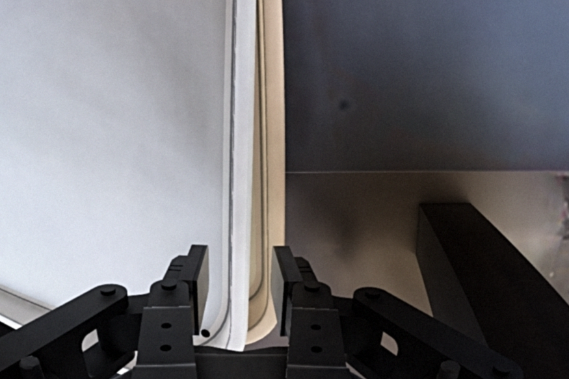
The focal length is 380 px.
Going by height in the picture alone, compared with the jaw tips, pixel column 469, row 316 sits lower.
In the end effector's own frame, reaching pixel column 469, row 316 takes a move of 280 millimeters to the right, 170 millimeters down and 200 millimeters forward.
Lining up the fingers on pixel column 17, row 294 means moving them 197 millimeters to the left and 87 millimeters down.
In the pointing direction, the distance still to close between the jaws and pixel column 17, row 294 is 117 millimeters.
